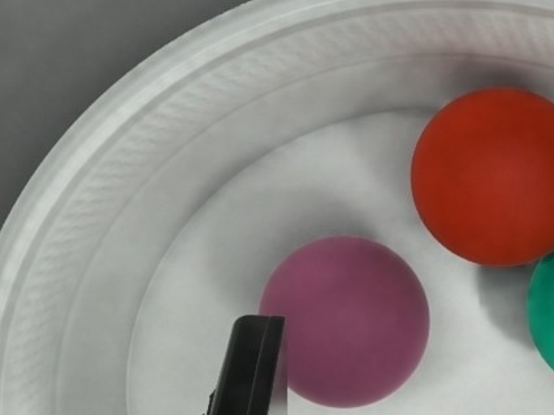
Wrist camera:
depth from camera for the mauve ball @ (338, 281)
Reply in plain English.

Roughly 24.3cm.

What is the distance between the red ball @ (526, 167) and the mauve ball @ (338, 281), measured point to point? Reply in plain English.

approx 4.8cm

How far off is the point at (542, 305) from the point at (22, 336)? Reply in plain English.

It comes to 12.1cm.

How far into the scene is the point at (398, 321), counting from the camera? Reply in plain English.

That's 24.3cm.

Estimate how far from the lens the red ball @ (526, 167) is. Reply in plain English.

It's about 22.6cm away.

Compute the depth of the point at (441, 4) in camera coordinates. Reply in plain English.

Roughly 23.3cm from the viewpoint.

How far is the point at (17, 323) from where the picture was taken? Reply in plain English.

That's 26.6cm.

